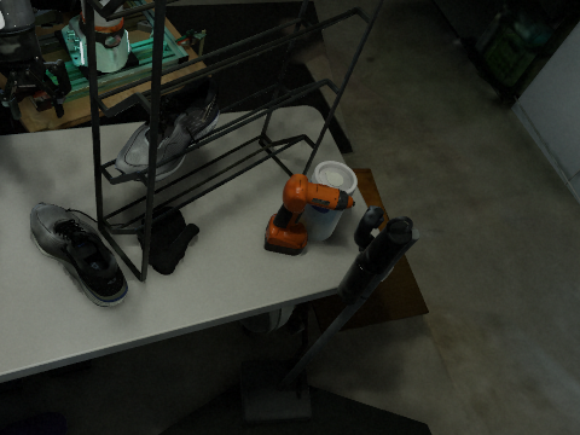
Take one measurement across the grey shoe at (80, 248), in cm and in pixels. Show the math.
True size ≈ 29.1 cm
Endpoints: (35, 205), (127, 293)
Apparent size = √((127 − 35)² + (293 − 205)²) = 127 px
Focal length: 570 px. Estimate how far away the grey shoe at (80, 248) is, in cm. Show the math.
Distance from the camera = focal length × true size / apparent size = 570 × 29.1 / 127 = 130.6 cm
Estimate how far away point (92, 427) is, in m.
1.891
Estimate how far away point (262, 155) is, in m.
1.610
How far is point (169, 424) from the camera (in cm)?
196.0
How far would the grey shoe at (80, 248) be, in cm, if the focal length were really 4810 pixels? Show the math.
Distance from the camera = focal length × true size / apparent size = 4810 × 29.1 / 127 = 1102.1 cm
